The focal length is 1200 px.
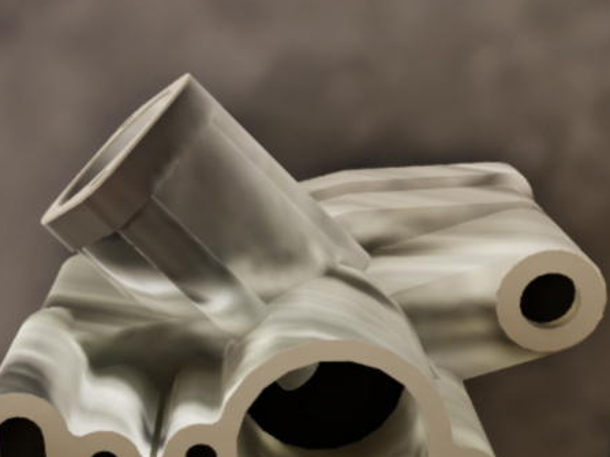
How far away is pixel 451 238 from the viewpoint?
18.3cm

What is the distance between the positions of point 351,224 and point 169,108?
41 millimetres

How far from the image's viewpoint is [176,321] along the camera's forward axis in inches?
6.37

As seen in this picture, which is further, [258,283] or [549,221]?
[549,221]

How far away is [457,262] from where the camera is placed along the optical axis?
171mm

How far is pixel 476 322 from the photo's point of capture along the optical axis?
0.555ft

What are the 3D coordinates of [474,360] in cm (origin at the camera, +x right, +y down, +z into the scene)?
(2.4, 1.9, 17.1)

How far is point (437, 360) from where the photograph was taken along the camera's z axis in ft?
0.56

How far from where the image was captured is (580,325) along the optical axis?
0.17 meters

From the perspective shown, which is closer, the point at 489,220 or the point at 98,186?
the point at 98,186

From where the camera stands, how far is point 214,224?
0.517 ft

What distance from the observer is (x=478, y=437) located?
0.490 feet

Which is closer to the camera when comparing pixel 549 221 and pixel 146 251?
pixel 146 251

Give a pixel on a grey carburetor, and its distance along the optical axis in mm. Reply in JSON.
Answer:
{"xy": [217, 389], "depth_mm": 152}

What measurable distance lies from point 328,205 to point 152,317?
4.2 cm

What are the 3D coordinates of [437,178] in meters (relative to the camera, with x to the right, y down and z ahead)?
(0.022, -0.008, 0.197)
